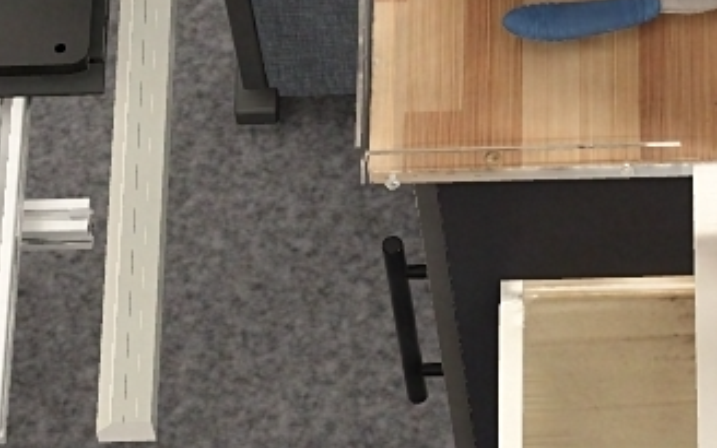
3D distance between the spot at (573, 9) and the blue-handled utensil seen at (610, 16) (m): 0.02
the spot at (261, 210) depth (from camera) (m): 2.94
depth of the blue-handled utensil seen at (610, 16) (m): 2.26
measured depth of the spot at (377, 293) (m): 2.90
closer: the spot at (429, 446) or the spot at (75, 234): spot at (75, 234)
